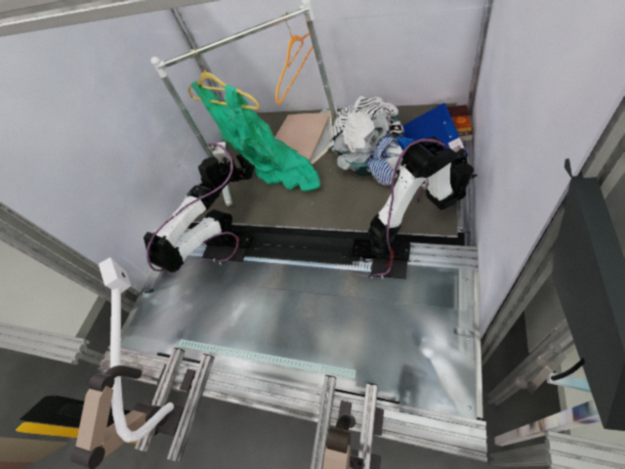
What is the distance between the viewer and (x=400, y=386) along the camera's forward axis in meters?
0.990

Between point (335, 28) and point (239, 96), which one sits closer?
point (239, 96)

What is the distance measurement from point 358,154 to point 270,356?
821mm

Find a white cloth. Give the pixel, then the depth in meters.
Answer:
[355,141], 1.369 meters

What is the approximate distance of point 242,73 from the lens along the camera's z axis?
1.697 metres

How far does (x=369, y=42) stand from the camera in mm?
1436

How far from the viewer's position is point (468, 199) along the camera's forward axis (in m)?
1.337

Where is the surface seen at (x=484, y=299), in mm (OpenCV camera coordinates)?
(488, 184, 987)

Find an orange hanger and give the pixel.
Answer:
(299, 38)

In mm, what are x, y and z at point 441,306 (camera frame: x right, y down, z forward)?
(404, 224, 1088)

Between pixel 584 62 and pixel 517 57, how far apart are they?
0.418 metres

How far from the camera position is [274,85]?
5.623ft

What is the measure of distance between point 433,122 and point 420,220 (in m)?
0.461

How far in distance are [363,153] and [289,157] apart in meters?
0.320

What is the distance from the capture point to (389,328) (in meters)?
1.086

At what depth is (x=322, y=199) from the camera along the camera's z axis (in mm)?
1439

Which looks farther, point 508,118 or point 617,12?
point 508,118

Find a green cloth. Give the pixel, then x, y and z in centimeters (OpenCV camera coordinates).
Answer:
[265,149], at (-19.2, -34.7, 141.3)

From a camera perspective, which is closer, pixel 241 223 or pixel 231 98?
pixel 231 98

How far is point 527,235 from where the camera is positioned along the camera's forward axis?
628 millimetres
